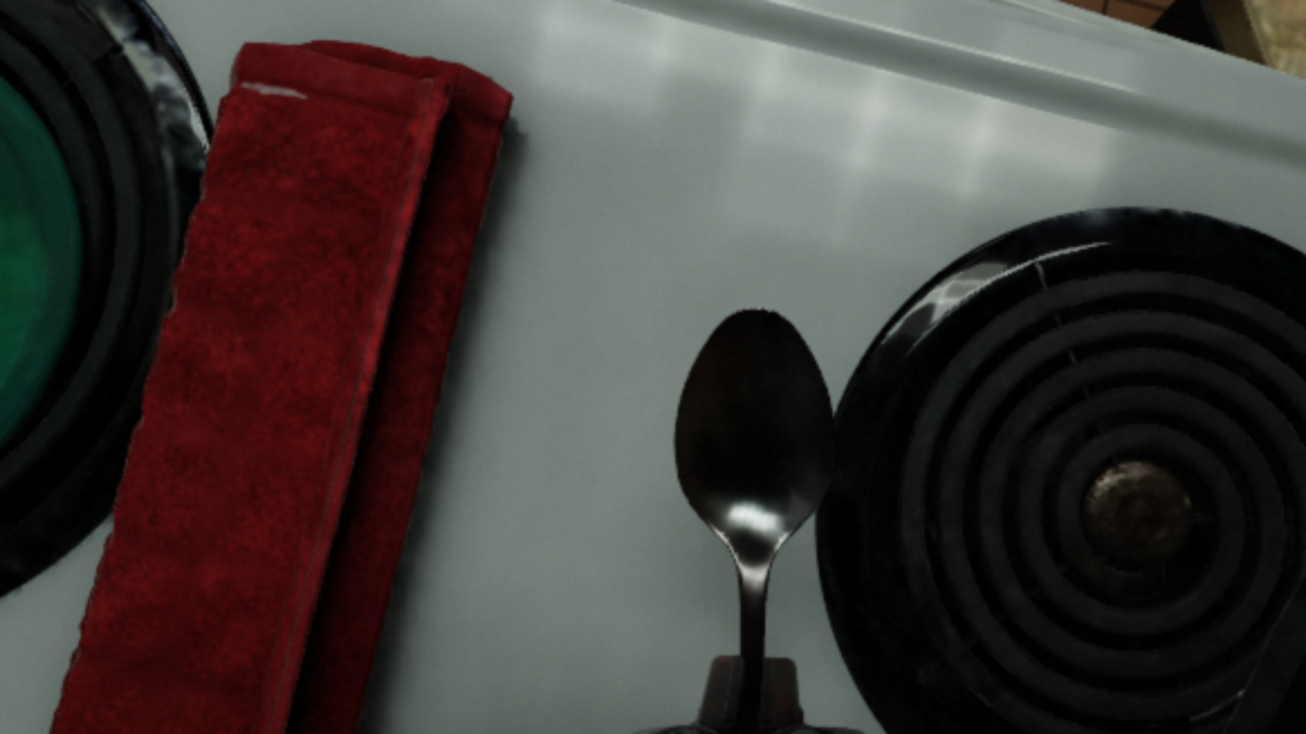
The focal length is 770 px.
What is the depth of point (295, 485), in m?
0.209
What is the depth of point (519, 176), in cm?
24.4
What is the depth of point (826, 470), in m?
0.154
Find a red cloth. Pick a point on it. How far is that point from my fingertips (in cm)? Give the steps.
Where the fingertips would meet: pixel (751, 712), depth: about 15.1 cm
Red cloth: pixel (207, 714), depth: about 20.5 cm
Ahead = object depth - fingertip depth = 20.5 - 15.1 = 5.4 cm
Right of the fingertips: about -14.5 cm
Down from the fingertips: about 2.5 cm
Distance = sqrt(ahead^2 + right^2 + down^2) = sqrt(5.4^2 + (-14.5)^2 + 2.5^2) = 15.7 cm
